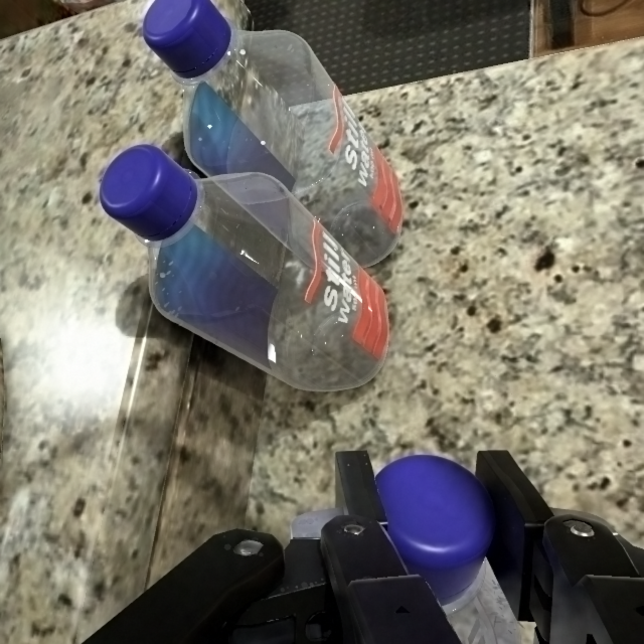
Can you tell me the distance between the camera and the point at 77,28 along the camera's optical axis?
0.397m

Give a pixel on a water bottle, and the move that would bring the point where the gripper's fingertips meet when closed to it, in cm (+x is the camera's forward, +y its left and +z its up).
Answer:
(283, 283), offset (9.3, 3.9, 5.7)

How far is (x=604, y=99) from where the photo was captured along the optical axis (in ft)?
1.181

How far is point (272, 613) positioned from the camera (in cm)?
10.9

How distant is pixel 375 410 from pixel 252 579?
0.256m

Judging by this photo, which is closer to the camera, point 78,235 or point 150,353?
point 150,353

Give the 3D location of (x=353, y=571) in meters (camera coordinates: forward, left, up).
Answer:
(0.105, -0.005, -0.039)

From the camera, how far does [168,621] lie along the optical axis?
0.305 feet

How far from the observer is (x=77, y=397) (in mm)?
294

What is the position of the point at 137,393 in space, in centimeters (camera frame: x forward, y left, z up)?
(28.4, 7.8, -3.1)

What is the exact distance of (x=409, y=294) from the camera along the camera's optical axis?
0.372 metres

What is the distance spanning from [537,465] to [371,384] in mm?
95

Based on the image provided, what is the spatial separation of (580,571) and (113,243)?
0.266m

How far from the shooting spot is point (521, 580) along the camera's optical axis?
0.429 ft

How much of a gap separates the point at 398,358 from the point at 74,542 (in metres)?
0.182

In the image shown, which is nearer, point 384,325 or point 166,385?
point 166,385

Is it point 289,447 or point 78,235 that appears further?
point 289,447

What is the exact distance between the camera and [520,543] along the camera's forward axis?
131mm
